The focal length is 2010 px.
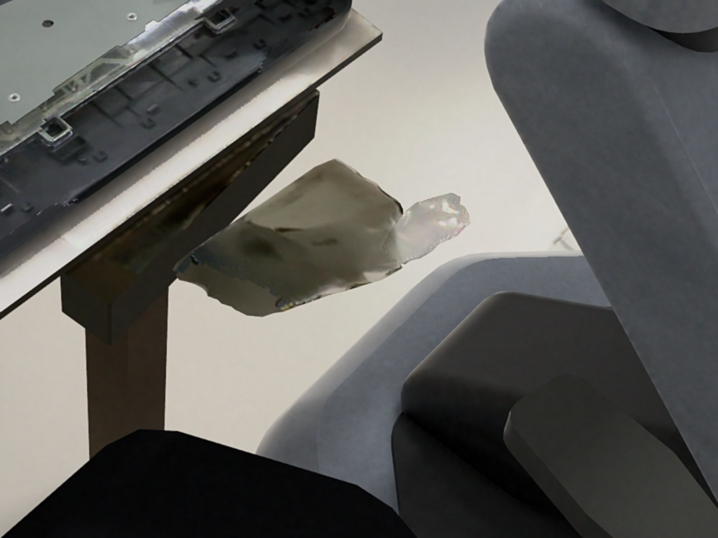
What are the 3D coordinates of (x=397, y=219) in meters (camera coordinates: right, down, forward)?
(0.027, -0.034, 1.380)

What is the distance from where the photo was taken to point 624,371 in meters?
1.532

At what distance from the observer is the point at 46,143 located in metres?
1.267

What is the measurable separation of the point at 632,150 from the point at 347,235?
0.218 m

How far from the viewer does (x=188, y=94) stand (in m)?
1.300

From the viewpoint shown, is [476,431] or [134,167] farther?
[476,431]

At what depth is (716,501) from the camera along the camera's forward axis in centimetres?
145.8

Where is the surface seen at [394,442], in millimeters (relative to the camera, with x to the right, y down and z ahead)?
(30, 145, 1675)

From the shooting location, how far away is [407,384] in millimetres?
1664

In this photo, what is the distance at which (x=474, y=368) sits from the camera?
161.7 cm

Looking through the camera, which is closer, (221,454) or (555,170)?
(555,170)

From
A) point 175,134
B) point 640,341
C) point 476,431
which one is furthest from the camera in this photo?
point 476,431

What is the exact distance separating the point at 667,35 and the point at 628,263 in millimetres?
175

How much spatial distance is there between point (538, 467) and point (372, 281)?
0.221 meters

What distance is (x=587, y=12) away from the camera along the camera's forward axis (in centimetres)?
119.7

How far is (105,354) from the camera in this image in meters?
1.727

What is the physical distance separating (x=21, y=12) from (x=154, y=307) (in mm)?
428
